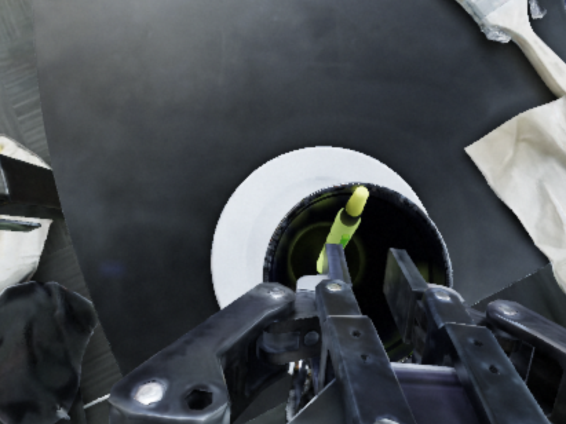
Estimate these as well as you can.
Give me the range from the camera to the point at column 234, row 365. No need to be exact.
approx. 10cm

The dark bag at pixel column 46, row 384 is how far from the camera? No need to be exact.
approx. 92cm

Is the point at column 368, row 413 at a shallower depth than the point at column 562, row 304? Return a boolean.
true

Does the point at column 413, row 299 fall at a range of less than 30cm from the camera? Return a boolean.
true

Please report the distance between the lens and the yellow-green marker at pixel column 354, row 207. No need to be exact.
approx. 18cm

